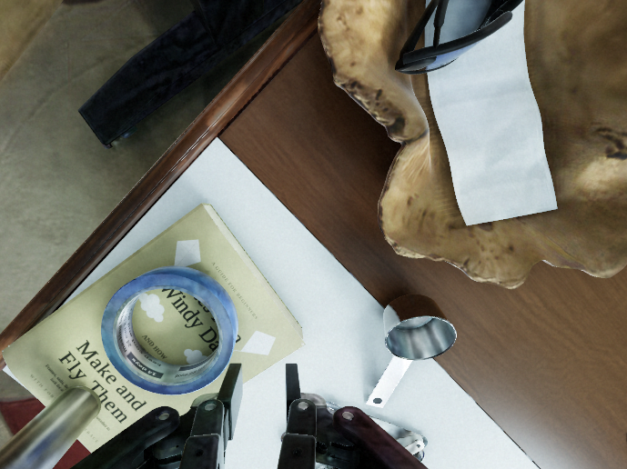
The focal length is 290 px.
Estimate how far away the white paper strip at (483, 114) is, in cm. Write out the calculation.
True size ≈ 7.9 cm
Edge pixels: (437, 122), (537, 106)
Size in pixels = √((537 − 437)² + (122 − 106)²) = 101 px
Depth = focal length × true size / size in pixels = 290 × 7.9 / 101 = 22.7 cm
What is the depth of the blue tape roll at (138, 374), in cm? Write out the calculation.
True size ≈ 9.7 cm
Edge pixels: (111, 361), (232, 301)
Size in pixels = √((232 − 111)² + (361 − 301)²) = 135 px
Depth = focal length × true size / size in pixels = 290 × 9.7 / 135 = 20.8 cm
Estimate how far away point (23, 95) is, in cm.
59.8
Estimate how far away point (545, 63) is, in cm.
22.2
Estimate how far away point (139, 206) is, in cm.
23.7
